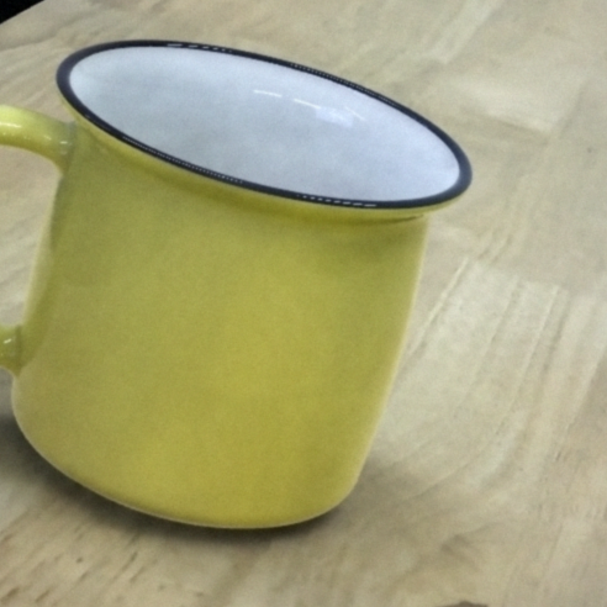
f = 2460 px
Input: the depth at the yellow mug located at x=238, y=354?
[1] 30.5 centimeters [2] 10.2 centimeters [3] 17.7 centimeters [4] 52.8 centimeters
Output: [4]
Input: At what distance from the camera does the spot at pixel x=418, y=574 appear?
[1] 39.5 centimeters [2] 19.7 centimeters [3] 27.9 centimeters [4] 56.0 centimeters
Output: [4]
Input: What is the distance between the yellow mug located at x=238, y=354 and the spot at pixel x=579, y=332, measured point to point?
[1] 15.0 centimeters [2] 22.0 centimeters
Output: [2]
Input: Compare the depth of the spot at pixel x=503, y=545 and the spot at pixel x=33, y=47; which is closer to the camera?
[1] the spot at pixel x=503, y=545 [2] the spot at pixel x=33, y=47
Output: [1]
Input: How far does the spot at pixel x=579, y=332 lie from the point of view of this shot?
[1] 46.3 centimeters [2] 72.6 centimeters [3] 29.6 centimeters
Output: [2]
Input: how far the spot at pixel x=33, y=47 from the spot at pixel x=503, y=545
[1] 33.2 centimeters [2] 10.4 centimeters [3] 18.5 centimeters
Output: [1]
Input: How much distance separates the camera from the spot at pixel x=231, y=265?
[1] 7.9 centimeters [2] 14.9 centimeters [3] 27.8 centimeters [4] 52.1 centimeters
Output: [4]
